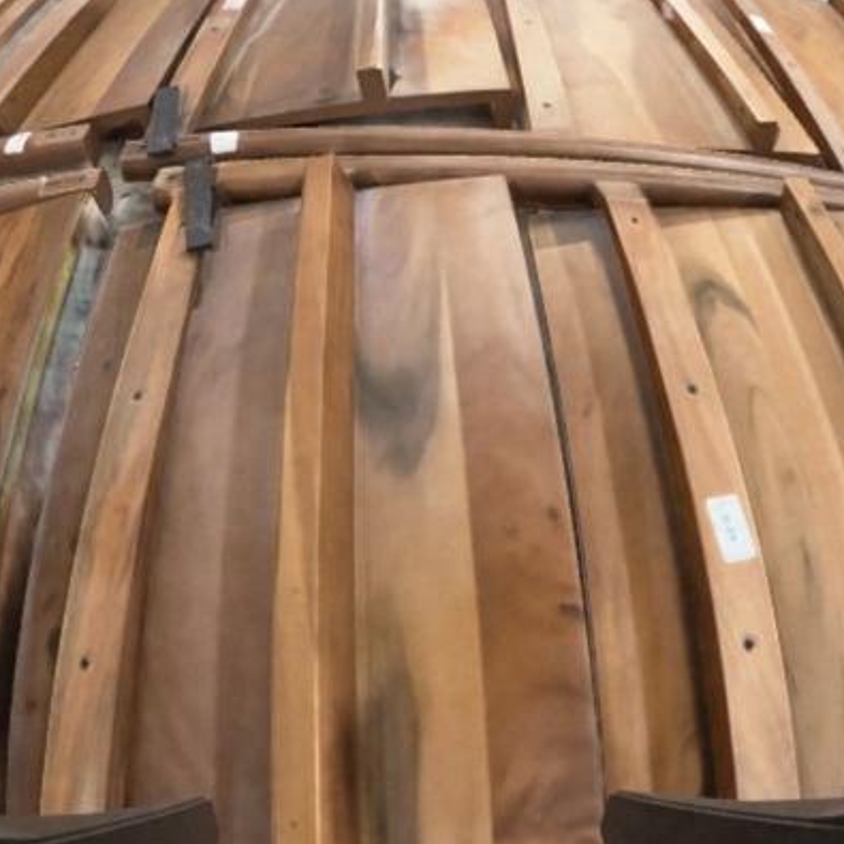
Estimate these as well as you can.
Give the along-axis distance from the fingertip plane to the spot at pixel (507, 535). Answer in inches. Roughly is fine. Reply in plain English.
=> Depth-wise, along the approach, the spot at pixel (507, 535) lies in front of the fingers by 8 inches.
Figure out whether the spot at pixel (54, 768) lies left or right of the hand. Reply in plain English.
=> Relative to my fingers, the spot at pixel (54, 768) is on my left.
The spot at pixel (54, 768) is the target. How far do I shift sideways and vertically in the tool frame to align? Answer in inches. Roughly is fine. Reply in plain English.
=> The alignment correction needed for the spot at pixel (54, 768) in the gripper's own frame is 6 inches left and 5 inches down.
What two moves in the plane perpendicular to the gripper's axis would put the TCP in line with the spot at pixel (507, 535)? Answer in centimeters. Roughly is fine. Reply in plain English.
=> To line the gripper up with the spot at pixel (507, 535) in its own frame, it should move 5 centimeters right and 4 centimeters down.
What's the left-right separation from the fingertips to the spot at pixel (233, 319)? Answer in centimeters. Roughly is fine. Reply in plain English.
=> With respect to the gripper tips, the lateral displacement of the spot at pixel (233, 319) is 10 centimeters left.
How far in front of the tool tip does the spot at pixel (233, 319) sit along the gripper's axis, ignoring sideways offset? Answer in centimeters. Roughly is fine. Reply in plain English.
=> The spot at pixel (233, 319) lies ahead of the gripper tips, along the gripper axis, by 33 centimeters.
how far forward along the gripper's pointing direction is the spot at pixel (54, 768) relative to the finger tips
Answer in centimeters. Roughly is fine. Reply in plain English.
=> Moving straight along its axis, the tool tip reaches the level of the spot at pixel (54, 768) after 12 centimeters.
